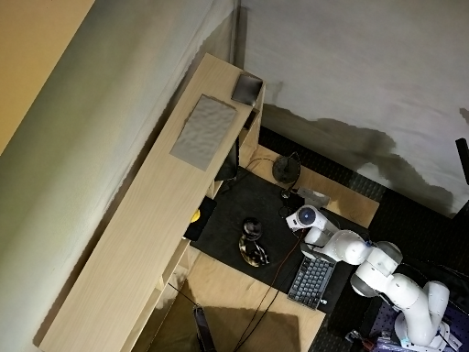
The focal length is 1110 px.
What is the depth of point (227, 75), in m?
4.021
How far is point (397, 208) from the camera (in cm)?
547.7
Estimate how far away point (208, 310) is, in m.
4.545
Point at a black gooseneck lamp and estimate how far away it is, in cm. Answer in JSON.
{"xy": [286, 168], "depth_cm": 465.7}
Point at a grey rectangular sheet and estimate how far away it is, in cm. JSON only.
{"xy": [199, 133], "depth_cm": 394.5}
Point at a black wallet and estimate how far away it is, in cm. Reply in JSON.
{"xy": [249, 97], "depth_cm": 398.4}
